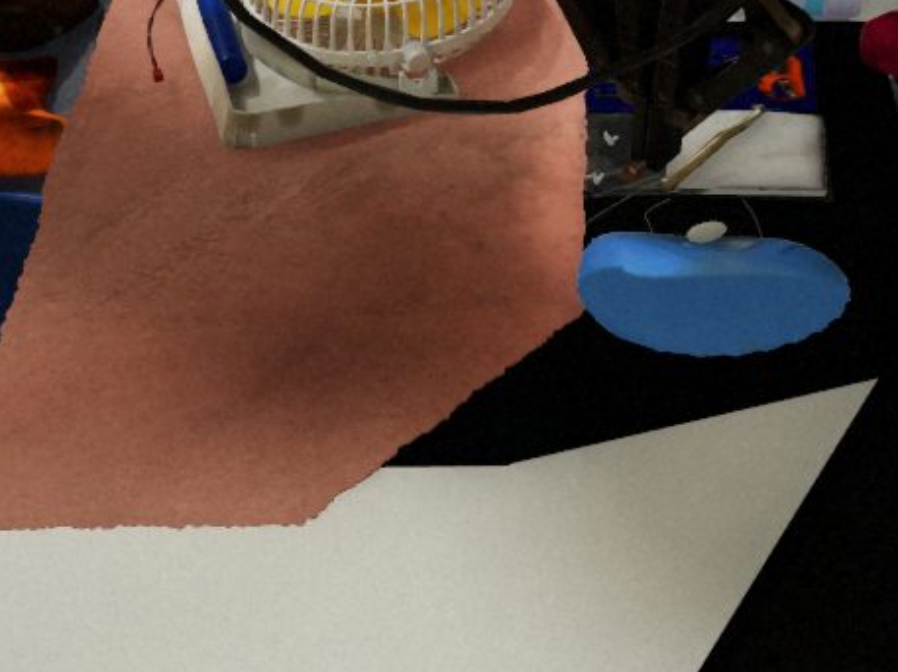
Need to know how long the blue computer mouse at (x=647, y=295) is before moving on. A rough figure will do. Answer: 13 cm
